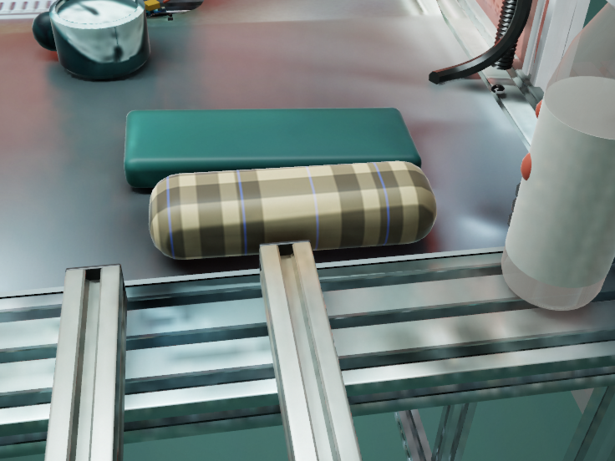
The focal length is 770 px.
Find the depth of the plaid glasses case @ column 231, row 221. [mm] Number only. 442
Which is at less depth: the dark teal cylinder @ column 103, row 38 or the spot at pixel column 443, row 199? spot at pixel column 443, row 199
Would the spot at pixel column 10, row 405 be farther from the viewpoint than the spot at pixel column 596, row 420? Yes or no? no
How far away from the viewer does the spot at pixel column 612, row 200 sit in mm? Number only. 386
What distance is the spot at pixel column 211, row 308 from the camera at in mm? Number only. 443
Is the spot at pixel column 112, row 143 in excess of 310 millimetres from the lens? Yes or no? yes
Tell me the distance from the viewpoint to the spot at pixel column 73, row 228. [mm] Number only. 487
